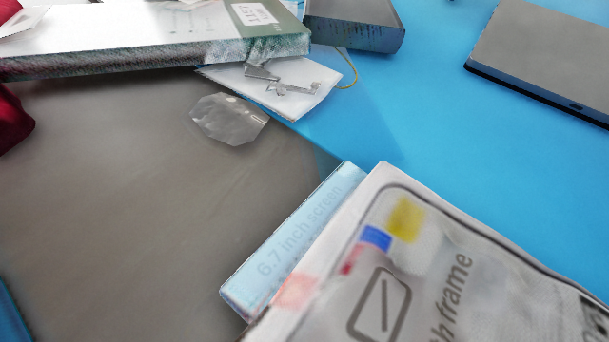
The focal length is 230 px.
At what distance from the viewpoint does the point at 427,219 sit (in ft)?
0.259

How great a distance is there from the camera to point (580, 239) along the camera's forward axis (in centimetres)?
11.3

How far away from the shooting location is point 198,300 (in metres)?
0.084

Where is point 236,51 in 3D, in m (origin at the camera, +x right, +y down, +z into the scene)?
(-0.045, -0.079, 0.149)

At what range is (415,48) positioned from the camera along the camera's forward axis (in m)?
0.210

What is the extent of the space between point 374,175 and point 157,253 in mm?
93

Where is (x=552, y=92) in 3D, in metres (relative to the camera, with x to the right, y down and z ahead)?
(0.189, -0.060, 0.172)

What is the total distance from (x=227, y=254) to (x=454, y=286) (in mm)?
81

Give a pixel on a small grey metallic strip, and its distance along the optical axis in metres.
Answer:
(279, 90), 0.141 metres

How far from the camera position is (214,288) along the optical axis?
86 mm

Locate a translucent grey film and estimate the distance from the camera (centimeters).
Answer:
(242, 128), 13.1 centimeters

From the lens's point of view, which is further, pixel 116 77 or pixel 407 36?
pixel 407 36

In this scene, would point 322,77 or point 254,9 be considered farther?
point 254,9

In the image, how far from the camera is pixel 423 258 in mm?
71

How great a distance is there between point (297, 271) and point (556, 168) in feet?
0.583

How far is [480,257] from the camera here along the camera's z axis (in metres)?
0.072

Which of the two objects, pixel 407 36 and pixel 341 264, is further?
pixel 407 36

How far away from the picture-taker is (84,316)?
0.077 m

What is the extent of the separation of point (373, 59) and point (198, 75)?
0.140 m

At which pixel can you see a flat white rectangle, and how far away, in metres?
(304, 69), 0.161 metres
